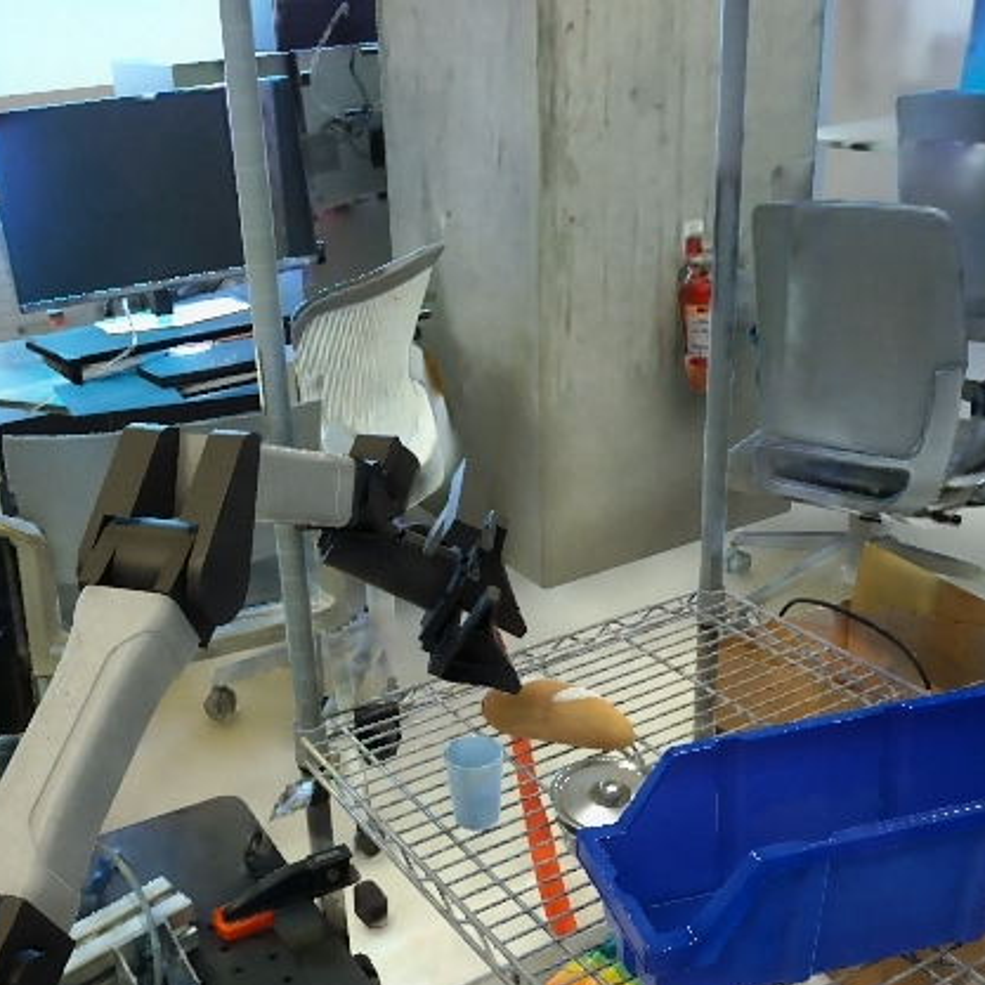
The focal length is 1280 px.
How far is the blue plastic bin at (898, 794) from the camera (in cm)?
88.6
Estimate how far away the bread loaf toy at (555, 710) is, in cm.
117.8
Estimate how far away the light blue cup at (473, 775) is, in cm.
106.4
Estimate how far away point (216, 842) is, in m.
1.020
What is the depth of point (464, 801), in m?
1.057
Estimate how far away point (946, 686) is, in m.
1.943
